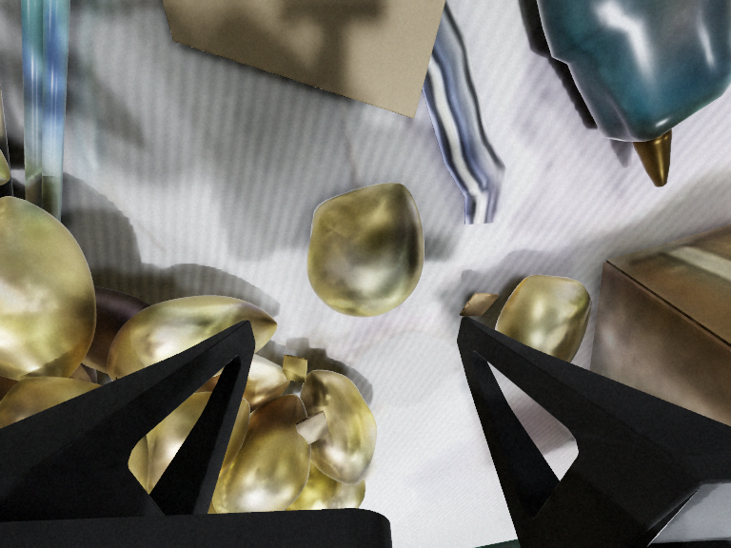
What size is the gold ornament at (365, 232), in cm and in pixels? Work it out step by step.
Actual size ≈ 7.4 cm
Edge pixels: (365, 186), (365, 317)
Apparent size = 317 - 186 = 131 px
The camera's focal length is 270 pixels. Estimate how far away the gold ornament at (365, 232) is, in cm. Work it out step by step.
Depth = focal length × actual size / apparent size = 270 × 7.4 / 131 = 15.3 cm
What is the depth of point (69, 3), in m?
0.112
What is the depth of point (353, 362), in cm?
22.3
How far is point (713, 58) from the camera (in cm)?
9.7
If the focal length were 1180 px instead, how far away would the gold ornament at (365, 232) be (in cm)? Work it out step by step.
Depth = focal length × actual size / apparent size = 1180 × 7.4 / 131 = 66.7 cm
